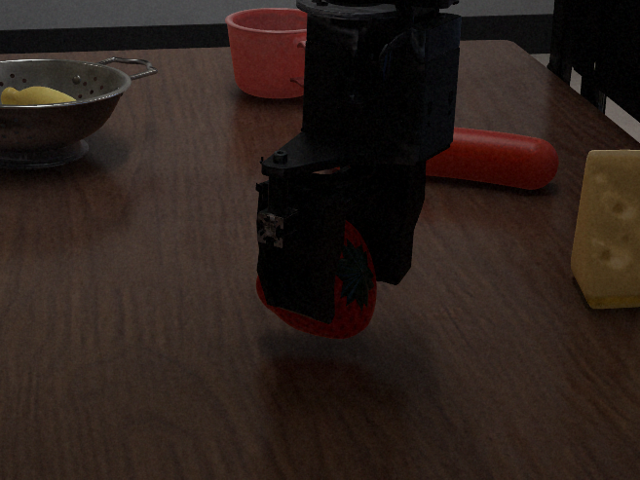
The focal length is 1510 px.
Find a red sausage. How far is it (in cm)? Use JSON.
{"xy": [473, 151], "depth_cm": 72.6}
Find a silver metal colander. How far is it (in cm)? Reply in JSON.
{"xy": [60, 129], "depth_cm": 73.4}
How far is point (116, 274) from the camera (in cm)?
62.6
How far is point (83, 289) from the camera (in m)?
0.610
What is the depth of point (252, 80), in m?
0.861
